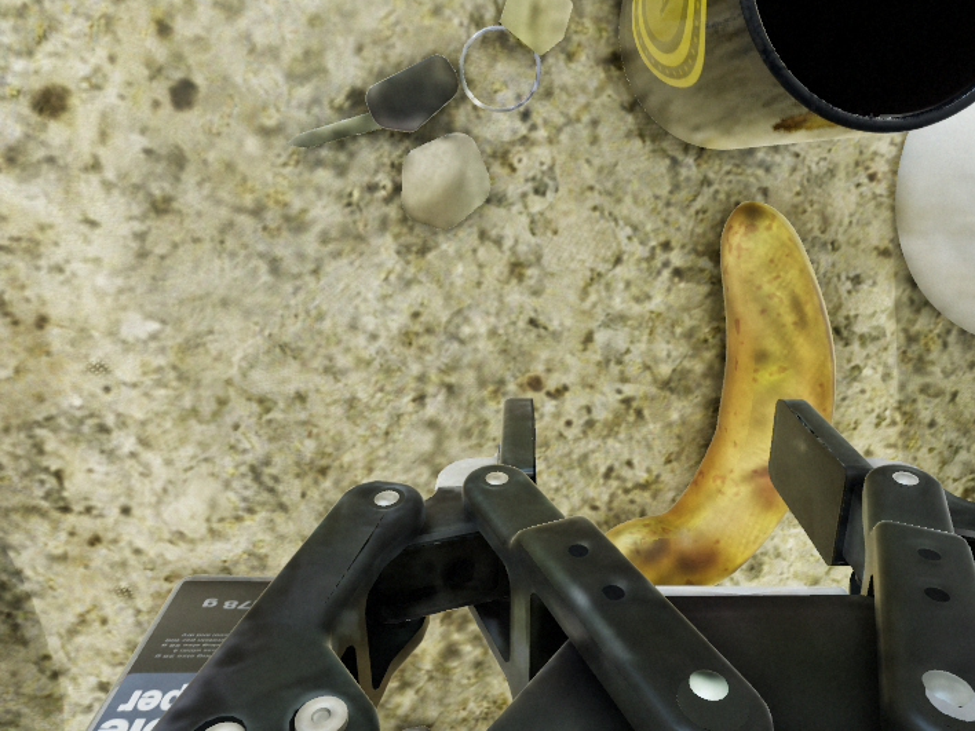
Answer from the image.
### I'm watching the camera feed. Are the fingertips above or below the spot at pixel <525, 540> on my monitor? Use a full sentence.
The fingertips appear above the spot at pixel <525, 540> in the photo.

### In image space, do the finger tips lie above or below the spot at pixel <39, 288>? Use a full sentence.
The finger tips appear below the spot at pixel <39, 288> in the picture.

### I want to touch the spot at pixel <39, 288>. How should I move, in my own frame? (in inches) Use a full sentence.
The move that takes the tool tip to the spot at pixel <39, 288>, in its own frame, is 7.8 in left, 0.7 in up and 3.0 in forward.

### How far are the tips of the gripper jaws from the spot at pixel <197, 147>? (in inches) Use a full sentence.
Measured from the fingertips, the spot at pixel <197, 147> is 7.1 in away.

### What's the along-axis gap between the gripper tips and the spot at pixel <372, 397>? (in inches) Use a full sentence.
Projected onto the approach axis, the distance from the fingertips to the spot at pixel <372, 397> comes to 3.5 in.

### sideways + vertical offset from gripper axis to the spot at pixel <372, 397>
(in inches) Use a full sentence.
The sideways and vertical offset from the gripper's axis to the spot at pixel <372, 397> is 3.5 in left and 1.2 in down.

